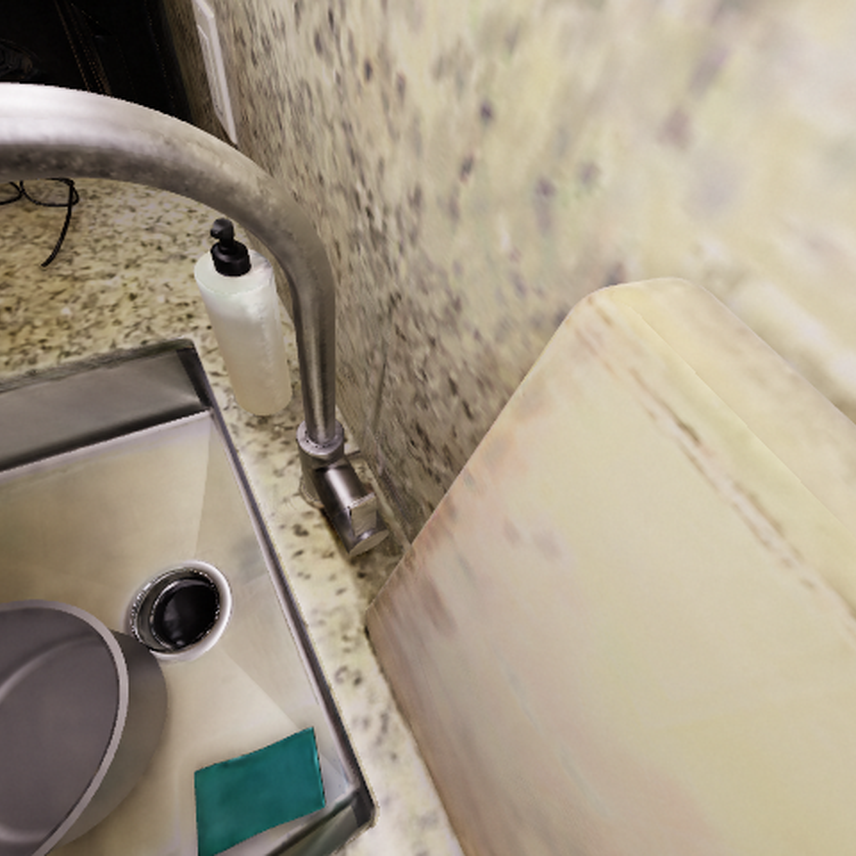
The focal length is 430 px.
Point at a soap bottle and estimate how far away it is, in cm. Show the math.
Pixel: (239, 311)
Opposite edges: (216, 337), (281, 326)
Apparent span = sqrt((281 - 216)**2 + (337 - 326)**2) = 66 px
Actual span ~ 5.6 cm
Depth = focal length * actual span / apparent span = 430 * 5.6 / 66 = 36.5 cm
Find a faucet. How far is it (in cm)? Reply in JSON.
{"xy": [318, 473], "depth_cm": 37.8}
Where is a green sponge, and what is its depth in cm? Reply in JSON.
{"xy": [248, 796], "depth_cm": 41.6}
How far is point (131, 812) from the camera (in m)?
0.414
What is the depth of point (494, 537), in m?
0.170
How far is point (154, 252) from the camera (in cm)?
58.7
